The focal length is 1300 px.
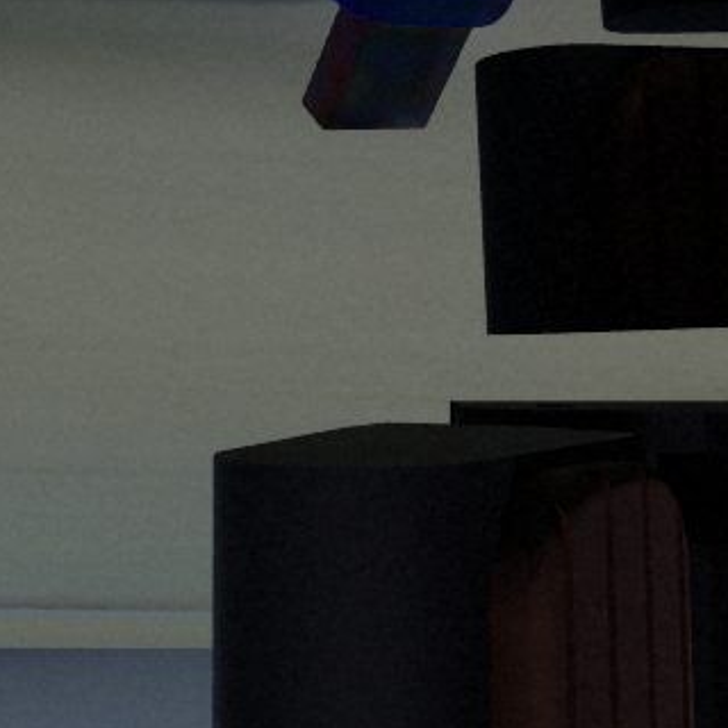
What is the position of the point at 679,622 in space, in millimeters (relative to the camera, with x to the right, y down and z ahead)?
(14, 11, 61)

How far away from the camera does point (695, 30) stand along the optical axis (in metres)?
0.11

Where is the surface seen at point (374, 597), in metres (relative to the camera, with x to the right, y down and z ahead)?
(0.000, 0.008, 0.048)

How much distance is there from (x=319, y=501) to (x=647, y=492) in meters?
0.02

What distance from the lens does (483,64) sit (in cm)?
9.0

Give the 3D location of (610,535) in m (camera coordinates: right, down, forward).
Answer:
(0.010, 0.007, 0.055)

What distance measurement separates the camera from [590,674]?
0.05 meters

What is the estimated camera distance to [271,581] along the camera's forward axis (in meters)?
0.05

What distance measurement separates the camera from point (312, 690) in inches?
1.88

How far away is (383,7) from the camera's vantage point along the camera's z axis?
105mm

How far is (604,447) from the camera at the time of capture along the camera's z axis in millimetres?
60

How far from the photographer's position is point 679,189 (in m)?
0.09

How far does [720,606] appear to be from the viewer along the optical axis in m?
0.07

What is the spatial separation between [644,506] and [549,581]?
0.01m
